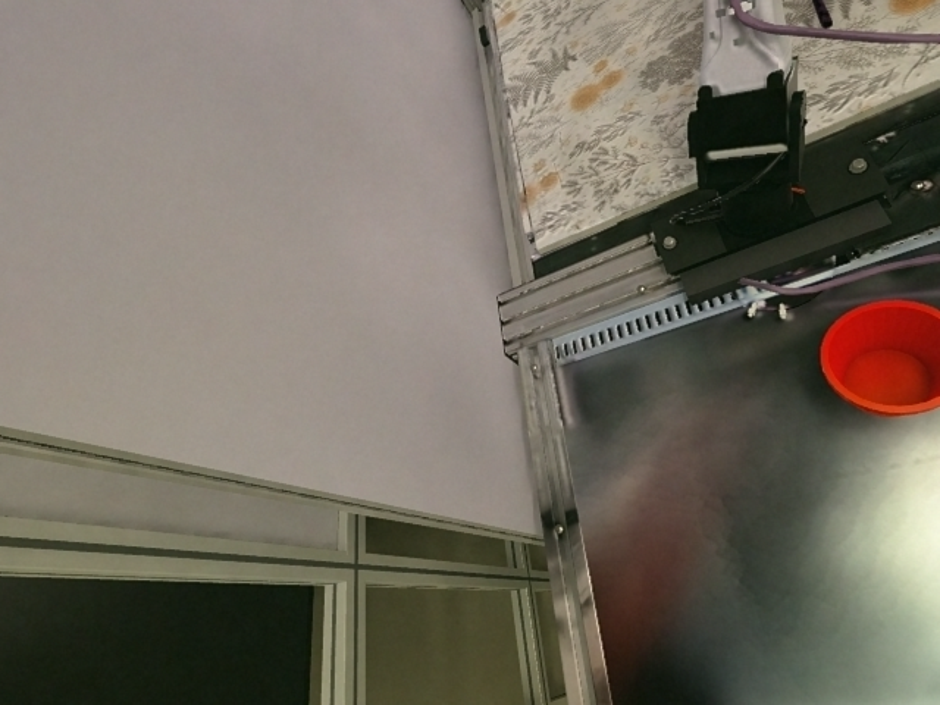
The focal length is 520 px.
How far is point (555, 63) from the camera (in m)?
0.824
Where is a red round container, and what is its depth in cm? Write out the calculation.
Location: (880, 381)
Endpoints: (880, 302), (880, 416)
Size in the image = 416 - 302 = 114 px
Actual size ≈ 9.0 cm
Distance from the camera = focal length · actual size / size in the image = 520 · 9.0 / 114 = 41.1 cm
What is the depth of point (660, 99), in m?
0.687
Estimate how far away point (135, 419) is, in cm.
25.3
